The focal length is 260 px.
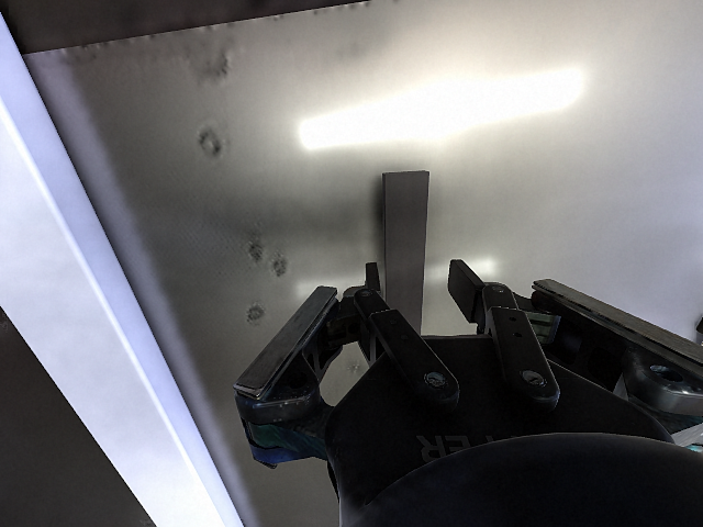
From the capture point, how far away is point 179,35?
13.9 centimetres

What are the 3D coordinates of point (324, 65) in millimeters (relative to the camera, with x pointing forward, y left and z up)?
(142, 15, 107)

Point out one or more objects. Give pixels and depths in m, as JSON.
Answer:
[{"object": "dark grey bar", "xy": [403, 223], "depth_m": 0.161}]

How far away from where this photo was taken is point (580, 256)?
181 millimetres

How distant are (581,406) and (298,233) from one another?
15.8cm

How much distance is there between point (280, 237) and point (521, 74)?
0.168 meters

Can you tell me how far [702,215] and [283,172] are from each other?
0.267m

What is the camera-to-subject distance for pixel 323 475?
0.285 meters

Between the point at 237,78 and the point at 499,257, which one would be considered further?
the point at 499,257

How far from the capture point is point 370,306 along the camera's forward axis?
11.0 cm

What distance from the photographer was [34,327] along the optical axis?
0.609ft

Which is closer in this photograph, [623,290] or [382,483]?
[382,483]

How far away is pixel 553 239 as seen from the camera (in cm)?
17.7

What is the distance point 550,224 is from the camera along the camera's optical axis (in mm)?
173

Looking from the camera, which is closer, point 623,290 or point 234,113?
point 234,113

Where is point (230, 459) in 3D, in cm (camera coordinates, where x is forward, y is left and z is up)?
(27.8, 12.8, -20.7)

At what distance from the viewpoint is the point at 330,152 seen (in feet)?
0.522

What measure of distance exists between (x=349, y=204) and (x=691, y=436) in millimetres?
160
